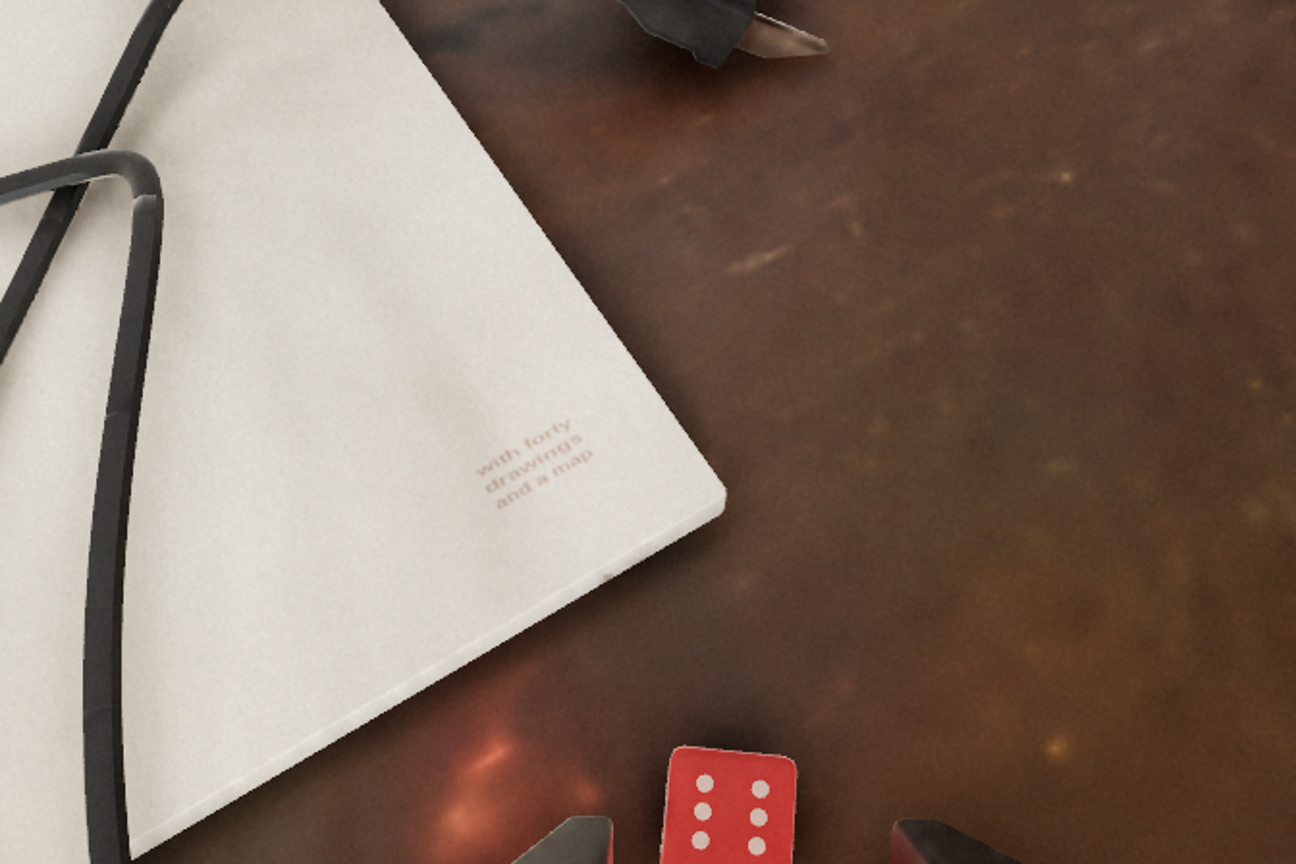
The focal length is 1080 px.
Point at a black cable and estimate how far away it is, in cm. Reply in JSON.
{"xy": [105, 641], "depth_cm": 11.0}
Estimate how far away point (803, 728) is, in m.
0.134
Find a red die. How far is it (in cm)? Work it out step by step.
Position in the image: (722, 832)
Edges: (665, 813), (794, 825)
Span in the image = sqrt((794 - 665)**2 + (825 - 813)**2) = 130 px
Physical span ~ 1.4 cm
Depth = focal length * physical span / span in the image = 1080 * 1.4 / 130 = 11.6 cm
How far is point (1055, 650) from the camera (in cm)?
13.6
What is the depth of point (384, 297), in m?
0.148
